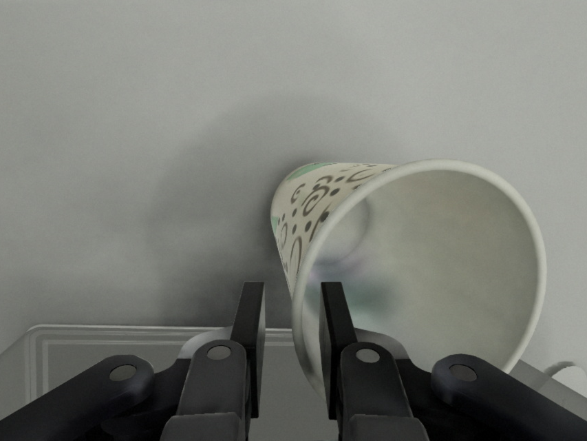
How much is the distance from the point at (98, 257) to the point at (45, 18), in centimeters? About 11.4 centimeters.
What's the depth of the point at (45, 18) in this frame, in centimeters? 17.2 centimeters from the camera.
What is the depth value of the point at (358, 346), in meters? The depth is 0.088 meters.
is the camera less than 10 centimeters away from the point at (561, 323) No
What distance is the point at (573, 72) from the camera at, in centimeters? Depth: 23.6 centimeters.
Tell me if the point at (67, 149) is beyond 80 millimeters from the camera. Yes
